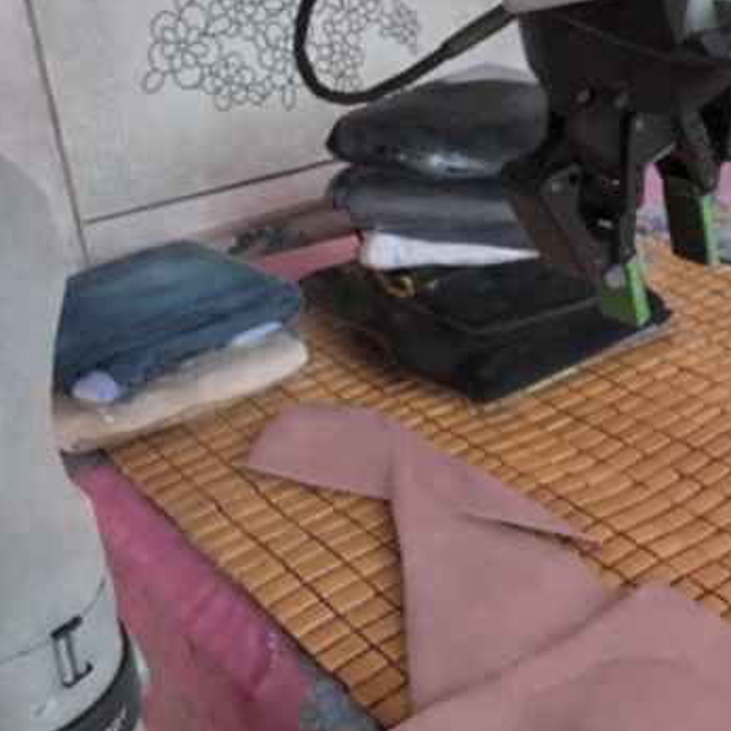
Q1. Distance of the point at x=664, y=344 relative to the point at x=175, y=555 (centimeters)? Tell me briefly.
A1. It's about 55.3 centimetres.

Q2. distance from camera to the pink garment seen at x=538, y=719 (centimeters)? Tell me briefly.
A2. Depth: 68.6 centimetres.

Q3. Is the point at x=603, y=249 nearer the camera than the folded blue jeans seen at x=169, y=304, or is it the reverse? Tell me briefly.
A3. the point at x=603, y=249

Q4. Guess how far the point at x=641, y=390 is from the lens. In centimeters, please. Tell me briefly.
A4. The camera is 105.7 centimetres from the point at x=641, y=390.

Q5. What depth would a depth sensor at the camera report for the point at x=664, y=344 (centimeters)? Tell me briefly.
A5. Around 114.2 centimetres.

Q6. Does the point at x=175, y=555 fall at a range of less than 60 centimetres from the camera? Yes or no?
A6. no

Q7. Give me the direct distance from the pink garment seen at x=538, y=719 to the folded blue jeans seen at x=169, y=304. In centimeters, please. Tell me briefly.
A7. Around 57.4 centimetres, point to point.

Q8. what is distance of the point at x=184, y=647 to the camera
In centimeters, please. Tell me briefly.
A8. Close to 86.5 centimetres.

